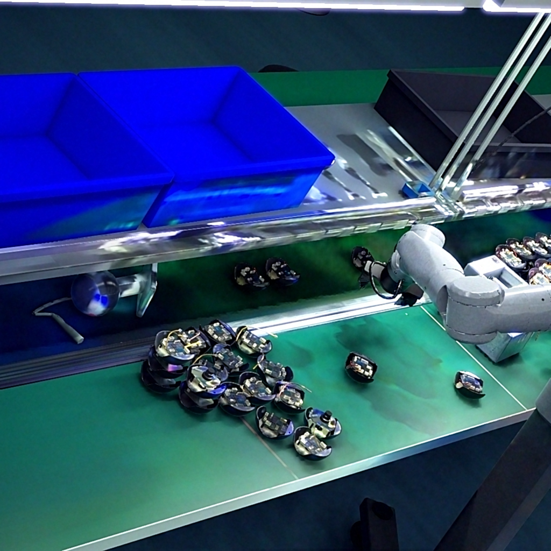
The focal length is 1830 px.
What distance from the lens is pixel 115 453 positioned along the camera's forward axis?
3.251m

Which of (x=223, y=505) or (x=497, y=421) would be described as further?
(x=497, y=421)

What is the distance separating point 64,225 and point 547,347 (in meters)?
1.548

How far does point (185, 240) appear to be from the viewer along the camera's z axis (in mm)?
3491

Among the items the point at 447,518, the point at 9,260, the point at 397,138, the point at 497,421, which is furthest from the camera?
the point at 447,518

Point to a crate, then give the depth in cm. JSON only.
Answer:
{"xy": [221, 164], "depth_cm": 382.6}

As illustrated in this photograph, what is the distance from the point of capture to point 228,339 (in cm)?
368.3

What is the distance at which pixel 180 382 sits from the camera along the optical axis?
11.379 feet

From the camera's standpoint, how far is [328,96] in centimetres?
496.4

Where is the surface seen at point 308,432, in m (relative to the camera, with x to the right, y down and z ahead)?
(0.063, 0.304, 3.540)

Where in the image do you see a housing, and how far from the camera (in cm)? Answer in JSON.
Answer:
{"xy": [244, 350], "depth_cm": 370.9}

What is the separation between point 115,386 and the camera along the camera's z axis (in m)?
3.416

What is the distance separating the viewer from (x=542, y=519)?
532.9 cm

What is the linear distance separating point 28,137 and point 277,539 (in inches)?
60.37

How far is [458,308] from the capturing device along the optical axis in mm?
3504

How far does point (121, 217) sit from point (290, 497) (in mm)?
1625

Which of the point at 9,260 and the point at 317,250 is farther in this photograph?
the point at 317,250

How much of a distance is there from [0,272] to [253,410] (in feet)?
2.114

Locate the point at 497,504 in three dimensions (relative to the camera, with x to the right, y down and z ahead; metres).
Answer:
(0.485, 0.500, 4.001)
